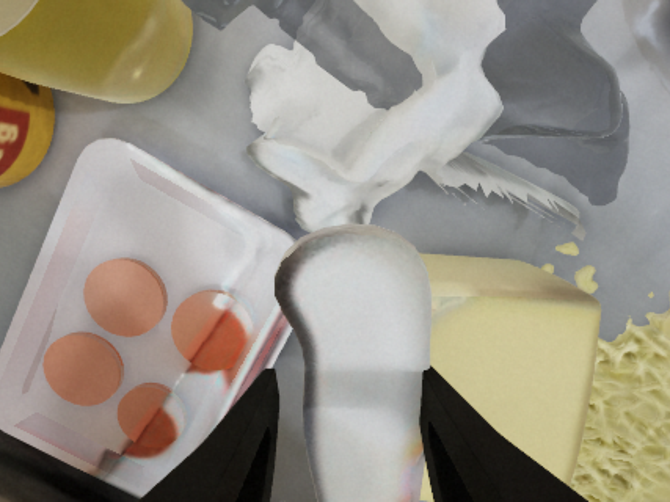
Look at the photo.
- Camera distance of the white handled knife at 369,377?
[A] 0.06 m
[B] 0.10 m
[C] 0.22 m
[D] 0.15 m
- B
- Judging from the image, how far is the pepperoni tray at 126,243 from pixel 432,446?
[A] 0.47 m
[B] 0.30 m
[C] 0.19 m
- C
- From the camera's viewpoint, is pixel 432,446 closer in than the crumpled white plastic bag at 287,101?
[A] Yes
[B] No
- A
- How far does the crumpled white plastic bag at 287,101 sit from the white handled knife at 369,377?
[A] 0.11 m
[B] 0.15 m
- B
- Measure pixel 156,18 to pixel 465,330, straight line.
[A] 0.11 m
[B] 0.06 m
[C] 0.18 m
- C
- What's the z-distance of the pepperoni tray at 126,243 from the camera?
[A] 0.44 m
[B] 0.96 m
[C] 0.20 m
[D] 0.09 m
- C
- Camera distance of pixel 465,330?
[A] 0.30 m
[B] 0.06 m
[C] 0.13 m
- C
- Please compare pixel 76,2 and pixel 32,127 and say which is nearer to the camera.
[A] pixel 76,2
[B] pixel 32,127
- A
